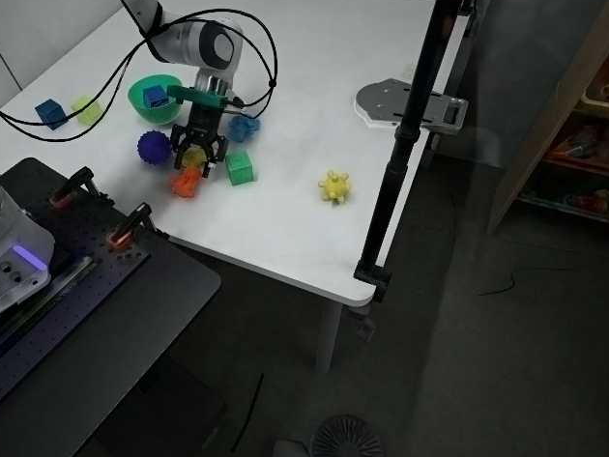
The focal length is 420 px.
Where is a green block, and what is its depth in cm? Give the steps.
Location: (243, 167)
Endpoints: (235, 152), (243, 183)
Size in the image = sqrt((243 - 235)**2 + (183 - 152)**2) = 32 px
Physical size ~ 7.5 cm
Depth = focal length * physical size / size in the image = 420 * 7.5 / 32 = 98.4 cm
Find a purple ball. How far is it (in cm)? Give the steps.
Location: (159, 150)
Endpoints: (150, 131), (158, 164)
Size in the image = sqrt((158 - 150)**2 + (164 - 131)**2) = 34 px
Physical size ~ 8.0 cm
Depth = focal length * physical size / size in the image = 420 * 8.0 / 34 = 98.8 cm
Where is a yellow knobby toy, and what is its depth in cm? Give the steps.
Location: (335, 191)
Endpoints: (318, 183), (350, 189)
Size in the image = sqrt((350 - 318)**2 + (189 - 183)**2) = 33 px
Physical size ~ 7.2 cm
Depth = focal length * physical size / size in the image = 420 * 7.2 / 33 = 91.6 cm
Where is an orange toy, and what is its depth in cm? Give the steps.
Location: (186, 187)
Endpoints: (178, 194), (189, 167)
Size in the image = sqrt((189 - 178)**2 + (194 - 167)**2) = 29 px
Physical size ~ 7.3 cm
Depth = focal length * physical size / size in the image = 420 * 7.3 / 29 = 105.7 cm
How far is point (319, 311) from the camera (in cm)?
160.9
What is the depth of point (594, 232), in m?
1.705
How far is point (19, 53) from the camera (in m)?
1.285
